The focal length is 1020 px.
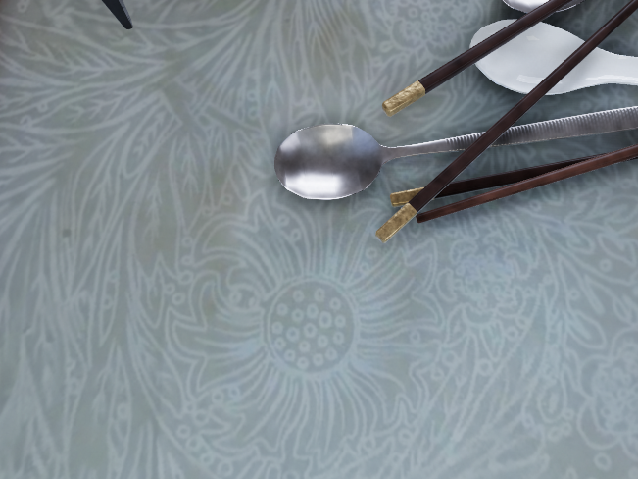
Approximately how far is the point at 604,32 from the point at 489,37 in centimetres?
6.0

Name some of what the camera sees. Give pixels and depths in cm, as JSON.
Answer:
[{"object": "brown chopstick", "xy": [599, 37], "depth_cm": 51.9}, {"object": "silver steel spoon", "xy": [339, 154], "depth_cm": 53.3}]

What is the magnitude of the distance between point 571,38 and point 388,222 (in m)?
0.140

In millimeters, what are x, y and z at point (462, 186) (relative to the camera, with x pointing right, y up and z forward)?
(73, 27, 522)

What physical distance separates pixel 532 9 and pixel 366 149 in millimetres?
113

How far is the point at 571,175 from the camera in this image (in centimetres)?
51.4

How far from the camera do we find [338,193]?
52.3cm

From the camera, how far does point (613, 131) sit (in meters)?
0.526

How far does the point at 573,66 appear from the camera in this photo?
0.516m

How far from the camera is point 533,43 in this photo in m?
0.533

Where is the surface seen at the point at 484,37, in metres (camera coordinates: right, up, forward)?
(0.086, 0.104, 0.526)

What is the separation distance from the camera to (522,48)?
1.751 ft

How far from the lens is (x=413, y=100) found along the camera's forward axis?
0.508 meters

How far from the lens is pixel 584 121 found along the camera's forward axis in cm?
52.7
